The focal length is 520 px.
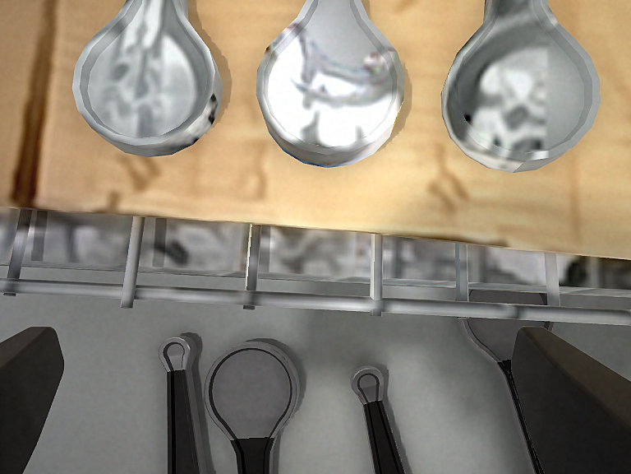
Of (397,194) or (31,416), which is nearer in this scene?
(31,416)

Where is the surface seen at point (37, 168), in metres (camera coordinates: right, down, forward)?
(-0.111, -0.027, 0.208)

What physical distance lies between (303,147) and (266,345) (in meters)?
0.158

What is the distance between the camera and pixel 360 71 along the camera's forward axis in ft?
0.650

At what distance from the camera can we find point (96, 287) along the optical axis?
20.7cm

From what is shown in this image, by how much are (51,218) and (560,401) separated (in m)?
0.218

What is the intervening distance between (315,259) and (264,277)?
0.104 ft

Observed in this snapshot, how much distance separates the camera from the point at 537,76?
0.198 metres

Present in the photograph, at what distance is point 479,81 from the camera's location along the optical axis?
0.650ft

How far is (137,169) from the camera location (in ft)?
0.681

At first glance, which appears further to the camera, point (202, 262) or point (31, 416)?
point (202, 262)

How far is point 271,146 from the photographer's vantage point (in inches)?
8.19

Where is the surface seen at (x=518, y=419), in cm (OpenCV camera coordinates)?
(11.6, 10.5, 30.0)

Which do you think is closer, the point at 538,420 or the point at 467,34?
the point at 538,420

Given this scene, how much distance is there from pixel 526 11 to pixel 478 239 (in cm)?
9.2

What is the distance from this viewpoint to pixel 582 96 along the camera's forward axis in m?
0.196

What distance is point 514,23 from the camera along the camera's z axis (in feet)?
0.665
